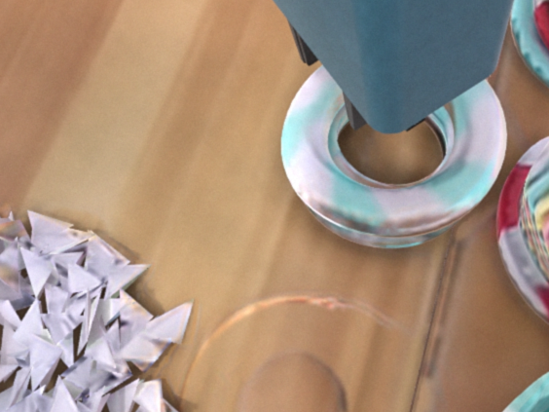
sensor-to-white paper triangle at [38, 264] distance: 29.6 cm
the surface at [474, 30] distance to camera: 15.2 cm
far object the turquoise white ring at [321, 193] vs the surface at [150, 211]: the surface at [150, 211]
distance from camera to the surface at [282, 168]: 30.6 cm
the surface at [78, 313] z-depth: 28.2 cm
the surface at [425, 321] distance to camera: 26.9 cm
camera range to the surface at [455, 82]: 17.2 cm
